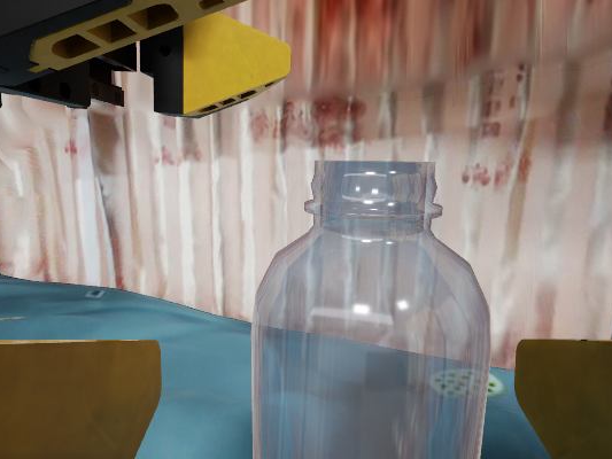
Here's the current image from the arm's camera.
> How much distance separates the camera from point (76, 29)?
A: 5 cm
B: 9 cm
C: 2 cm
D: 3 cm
B: 9 cm
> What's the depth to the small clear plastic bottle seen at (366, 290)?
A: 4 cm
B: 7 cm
B: 7 cm
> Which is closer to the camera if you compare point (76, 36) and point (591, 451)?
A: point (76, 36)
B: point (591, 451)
B: point (591, 451)
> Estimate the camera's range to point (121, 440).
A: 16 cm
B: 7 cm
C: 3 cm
B: 7 cm
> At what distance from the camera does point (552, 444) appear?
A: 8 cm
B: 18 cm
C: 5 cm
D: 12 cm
A: 8 cm
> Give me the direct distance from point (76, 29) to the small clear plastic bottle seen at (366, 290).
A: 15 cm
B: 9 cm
B: 9 cm
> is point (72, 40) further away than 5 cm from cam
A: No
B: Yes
B: Yes
